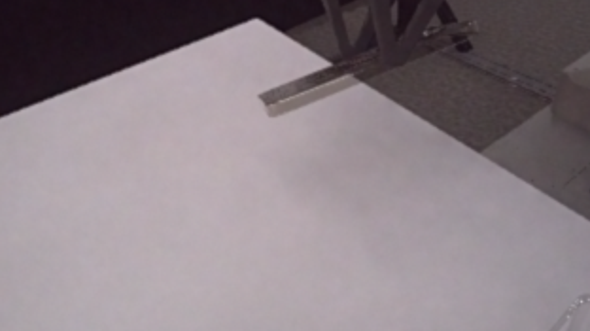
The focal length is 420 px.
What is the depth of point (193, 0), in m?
1.58
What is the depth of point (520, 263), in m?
0.34
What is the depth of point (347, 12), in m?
2.07
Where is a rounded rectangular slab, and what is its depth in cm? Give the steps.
Location: (337, 82)
Edges: (263, 107), (381, 60)
Apparent size = sqrt((381 - 263)**2 + (107 - 60)**2) = 127 px
Physical size ~ 8.7 cm
Distance = focal length * physical size / apparent size = 420 * 8.7 / 127 = 28.8 cm
